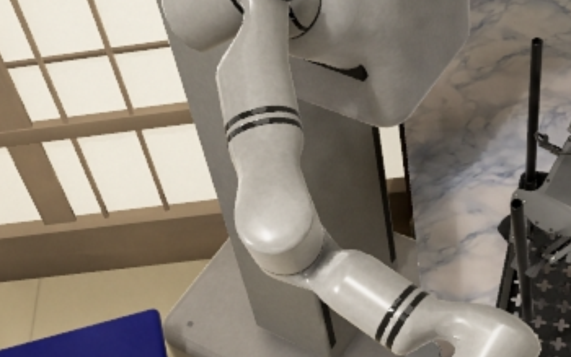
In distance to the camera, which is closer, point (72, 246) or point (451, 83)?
point (451, 83)

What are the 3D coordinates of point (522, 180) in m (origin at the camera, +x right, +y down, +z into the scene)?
(0.297, 0.002, 1.467)

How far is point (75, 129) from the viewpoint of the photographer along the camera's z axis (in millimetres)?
2229

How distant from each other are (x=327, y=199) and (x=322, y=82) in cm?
34.9

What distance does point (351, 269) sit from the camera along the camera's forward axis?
0.986m

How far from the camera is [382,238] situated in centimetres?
192.7

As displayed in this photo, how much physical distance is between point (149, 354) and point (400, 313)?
959 millimetres

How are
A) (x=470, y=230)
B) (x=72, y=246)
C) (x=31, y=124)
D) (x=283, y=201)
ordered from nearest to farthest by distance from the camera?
(x=283, y=201)
(x=470, y=230)
(x=31, y=124)
(x=72, y=246)

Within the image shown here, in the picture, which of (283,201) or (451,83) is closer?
(283,201)

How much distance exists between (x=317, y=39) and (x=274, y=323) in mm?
832

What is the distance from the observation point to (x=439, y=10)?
1347 mm

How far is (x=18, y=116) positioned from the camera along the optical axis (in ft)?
7.232

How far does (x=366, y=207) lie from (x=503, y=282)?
1.536ft

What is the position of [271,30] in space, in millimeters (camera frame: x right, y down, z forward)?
(-13, -137, 1076)

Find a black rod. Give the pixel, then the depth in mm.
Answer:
[521,227], 1091 mm

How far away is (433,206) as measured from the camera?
5.268 feet

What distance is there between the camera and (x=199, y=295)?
2085 mm

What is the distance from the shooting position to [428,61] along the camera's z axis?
137.0cm
